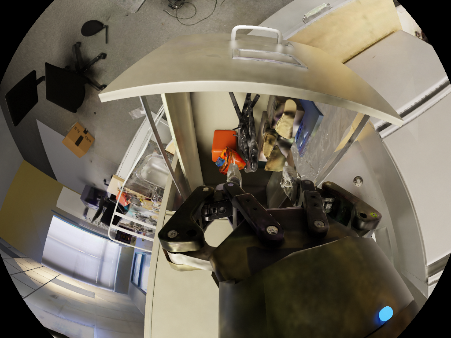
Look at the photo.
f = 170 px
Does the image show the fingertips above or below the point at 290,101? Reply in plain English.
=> The fingertips appear below the point at 290,101 in the image.
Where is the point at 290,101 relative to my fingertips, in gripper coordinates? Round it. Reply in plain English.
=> It's 4 inches right, 3 inches up and 7 inches forward in the gripper's frame.
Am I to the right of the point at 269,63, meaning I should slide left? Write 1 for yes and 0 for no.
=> 0
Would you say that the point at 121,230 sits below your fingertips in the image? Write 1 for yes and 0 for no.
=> 1.
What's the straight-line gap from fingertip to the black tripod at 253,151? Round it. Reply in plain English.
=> Distance is 5 inches.
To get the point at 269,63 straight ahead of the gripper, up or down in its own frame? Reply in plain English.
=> In gripper coordinates, the vertical direction toward the point at 269,63 is up.
